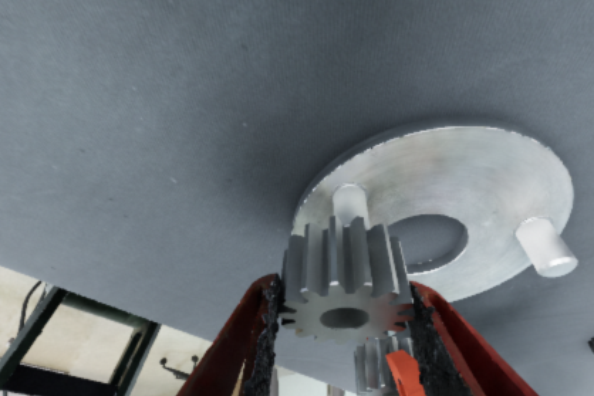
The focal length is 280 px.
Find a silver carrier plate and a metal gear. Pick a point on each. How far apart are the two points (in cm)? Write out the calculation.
Silver carrier plate: at (527, 224), depth: about 13.4 cm
Metal gear: at (340, 300), depth: about 7.9 cm
Gap across the image: about 9.7 cm
Depth gap = 13.4 - 7.9 = 5.5 cm
Distance = sqrt(gap across the image^2 + depth gap^2) = sqrt(9.7^2 + 5.5^2) = 11.2 cm
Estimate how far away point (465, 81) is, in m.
0.098
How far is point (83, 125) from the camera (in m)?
0.114
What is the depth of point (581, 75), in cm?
9.6
